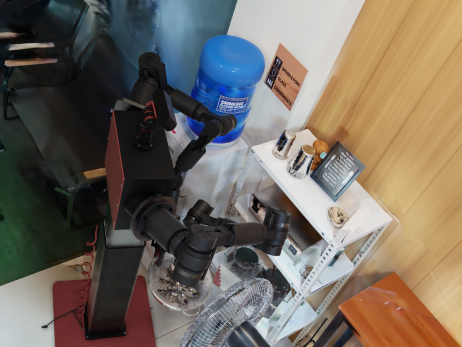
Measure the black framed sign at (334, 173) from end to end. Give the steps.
Physical size ~ 17.2 cm
Opposite edges: (321, 188), (352, 153)
Size in the image = sqrt((352 - 321)**2 + (188 - 153)**2) = 47 px
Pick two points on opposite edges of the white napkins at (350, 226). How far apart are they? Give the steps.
Physical size ~ 15.9 cm
Opposite edges: (336, 242), (366, 208)
Size in the image = sqrt((366 - 336)**2 + (242 - 208)**2) = 45 px
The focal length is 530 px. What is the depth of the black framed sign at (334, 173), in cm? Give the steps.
Distance from the camera = focal length * physical size / size in the image = 530 * 17.2 / 47 = 194.0 cm
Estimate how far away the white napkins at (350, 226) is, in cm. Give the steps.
Distance from the camera = focal length * physical size / size in the image = 530 * 15.9 / 45 = 187.3 cm
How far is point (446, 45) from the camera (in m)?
1.65
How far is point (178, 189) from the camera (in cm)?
217.7
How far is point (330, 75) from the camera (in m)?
2.06
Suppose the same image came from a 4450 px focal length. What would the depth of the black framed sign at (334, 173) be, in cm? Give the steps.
Distance from the camera = focal length * physical size / size in the image = 4450 * 17.2 / 47 = 1628.5 cm
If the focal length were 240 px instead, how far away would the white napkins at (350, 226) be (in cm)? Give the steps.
Distance from the camera = focal length * physical size / size in the image = 240 * 15.9 / 45 = 84.8 cm
